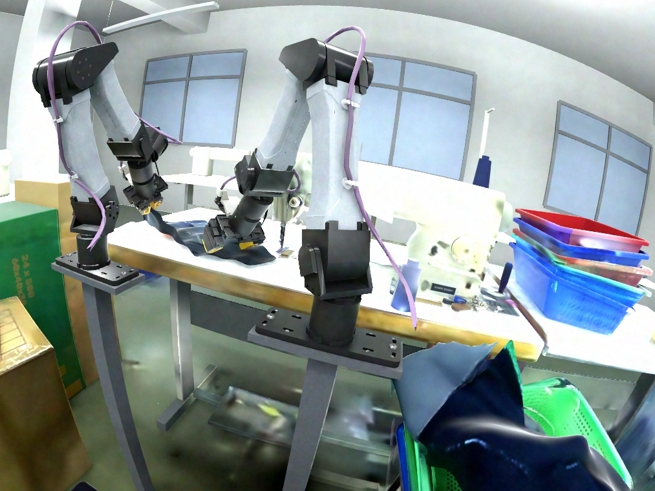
(1) Check which of the surface at column 615, row 247 and the surface at column 343, row 167 is farther from the camera.
Solution: Of the surface at column 615, row 247 and the surface at column 343, row 167, the camera is farther from the surface at column 615, row 247.
(2) Check which of the surface at column 239, row 241 and the surface at column 339, row 163 is farther from the camera.
Solution: Of the surface at column 239, row 241 and the surface at column 339, row 163, the camera is farther from the surface at column 239, row 241.
(3) Check which of the surface at column 557, row 479 and the surface at column 50, row 200 is farther from the camera.
Solution: Of the surface at column 557, row 479 and the surface at column 50, row 200, the camera is farther from the surface at column 50, row 200.
(4) Length of the straight line joining the surface at column 50, row 200 and the surface at column 339, row 163, in meters? Round it.
Solution: The vector from the surface at column 50, row 200 to the surface at column 339, row 163 has a length of 1.12m.
(5) Using depth, how far is the surface at column 239, row 241 from the surface at column 557, row 479, in meters? Round it.
Solution: Going straight from the surface at column 239, row 241 to the surface at column 557, row 479 covers 0.70m.
(6) Checking: how far is the surface at column 104, row 94 from my camera right now, in meters? Round it.
Solution: The surface at column 104, row 94 is at a depth of 0.42m.
